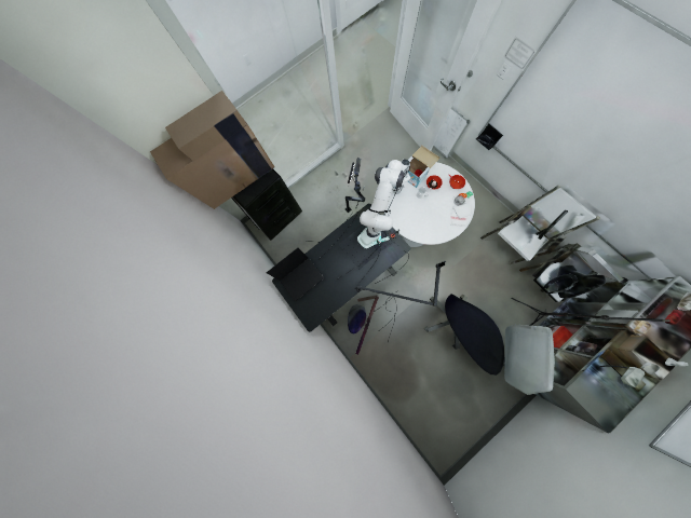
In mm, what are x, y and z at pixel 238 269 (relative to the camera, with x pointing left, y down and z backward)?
(826, 79, -1674)

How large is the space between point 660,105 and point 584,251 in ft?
3.662

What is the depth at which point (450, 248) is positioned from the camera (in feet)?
9.339

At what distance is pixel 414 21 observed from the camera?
214.0cm

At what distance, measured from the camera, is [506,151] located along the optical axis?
2.404m

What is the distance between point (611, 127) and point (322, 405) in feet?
9.398

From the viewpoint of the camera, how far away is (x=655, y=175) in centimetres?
162.9

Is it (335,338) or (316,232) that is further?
(316,232)

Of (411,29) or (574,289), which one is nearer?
(574,289)

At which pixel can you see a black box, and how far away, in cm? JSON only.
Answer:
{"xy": [270, 214], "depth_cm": 252.5}

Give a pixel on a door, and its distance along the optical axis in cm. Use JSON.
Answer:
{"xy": [423, 80], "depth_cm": 245.8}

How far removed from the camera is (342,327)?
2.747m

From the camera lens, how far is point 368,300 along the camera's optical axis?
109.84 inches

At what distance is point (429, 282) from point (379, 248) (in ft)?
3.776

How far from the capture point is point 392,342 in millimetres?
2673

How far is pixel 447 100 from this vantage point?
7.596ft

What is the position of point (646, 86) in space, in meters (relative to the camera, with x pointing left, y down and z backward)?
(-1.941, -1.111, -1.405)

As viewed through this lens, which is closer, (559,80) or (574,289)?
(559,80)

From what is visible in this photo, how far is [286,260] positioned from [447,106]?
236.6 cm

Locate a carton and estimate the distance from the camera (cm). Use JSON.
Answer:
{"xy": [212, 172], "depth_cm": 180.9}

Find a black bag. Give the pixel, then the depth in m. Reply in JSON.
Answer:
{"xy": [572, 288], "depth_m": 2.025}
